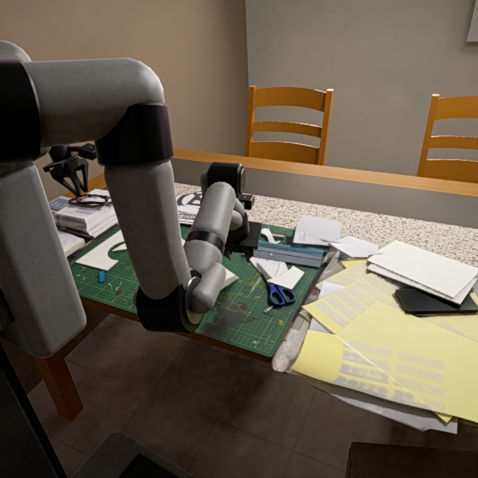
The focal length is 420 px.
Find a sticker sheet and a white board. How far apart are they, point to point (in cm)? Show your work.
Sticker sheet: pixel (422, 371), depth ≈ 70.9 cm
White board: pixel (401, 260), depth ≈ 96.8 cm
Difference across the image ≈ 18.6 cm
Depth difference = 96.8 − 70.9 = 25.9 cm
Total distance = √(difference across the image² + depth difference²) = √(18.6² + 25.9²) = 31.9 cm
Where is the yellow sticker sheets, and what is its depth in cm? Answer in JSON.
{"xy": [365, 290], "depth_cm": 89.6}
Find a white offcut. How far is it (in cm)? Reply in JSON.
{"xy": [294, 276], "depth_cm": 95.5}
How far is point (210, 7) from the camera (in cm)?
231.5
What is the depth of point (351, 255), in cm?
99.9
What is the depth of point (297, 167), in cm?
151.0
